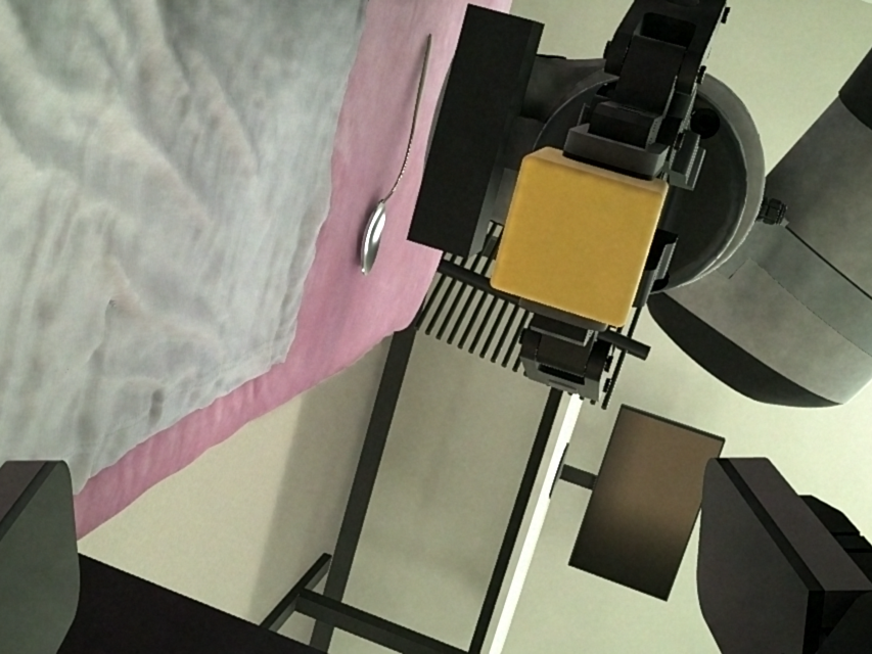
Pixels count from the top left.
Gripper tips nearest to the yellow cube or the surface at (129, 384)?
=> the yellow cube
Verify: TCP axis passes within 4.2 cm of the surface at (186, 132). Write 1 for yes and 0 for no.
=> 0
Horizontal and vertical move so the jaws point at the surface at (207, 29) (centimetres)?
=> left by 7.2 cm / up by 5.5 cm
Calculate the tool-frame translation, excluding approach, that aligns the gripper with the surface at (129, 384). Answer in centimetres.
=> left by 10.9 cm / down by 8.7 cm
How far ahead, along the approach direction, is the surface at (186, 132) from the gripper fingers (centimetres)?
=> around 31.8 cm
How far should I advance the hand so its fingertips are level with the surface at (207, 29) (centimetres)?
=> around 31.9 cm
